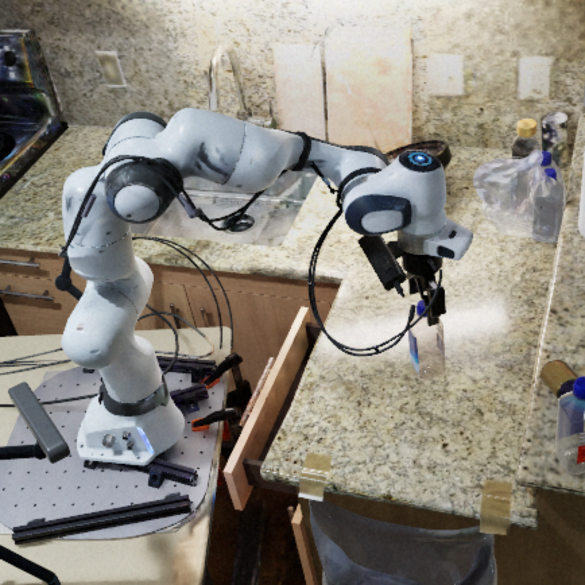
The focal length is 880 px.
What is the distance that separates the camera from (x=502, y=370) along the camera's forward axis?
1.772 metres

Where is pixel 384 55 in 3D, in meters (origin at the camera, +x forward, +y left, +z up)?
(2.276, -0.240, 0.616)

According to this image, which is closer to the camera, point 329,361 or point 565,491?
point 565,491

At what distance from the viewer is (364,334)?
1.904 meters

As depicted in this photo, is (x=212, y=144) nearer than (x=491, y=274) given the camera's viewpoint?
Yes

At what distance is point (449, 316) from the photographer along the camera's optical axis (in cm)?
191.0

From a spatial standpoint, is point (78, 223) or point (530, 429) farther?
point (530, 429)

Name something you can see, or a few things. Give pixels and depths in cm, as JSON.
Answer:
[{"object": "board", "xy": [302, 84], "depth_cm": 240.8}]

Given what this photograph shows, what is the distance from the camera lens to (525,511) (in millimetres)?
1524

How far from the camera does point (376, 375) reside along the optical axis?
1.810 metres

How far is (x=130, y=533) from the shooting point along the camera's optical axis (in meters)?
1.696

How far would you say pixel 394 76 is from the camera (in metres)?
2.297

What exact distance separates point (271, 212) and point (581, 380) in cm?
137.5

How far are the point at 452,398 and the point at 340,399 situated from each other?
22.0 cm

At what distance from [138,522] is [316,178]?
45.53 inches

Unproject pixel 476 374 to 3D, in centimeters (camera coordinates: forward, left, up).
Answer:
(177.4, -36.8, -16.3)

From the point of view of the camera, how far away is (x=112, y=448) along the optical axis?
70.84 inches

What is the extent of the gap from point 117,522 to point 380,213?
786 millimetres
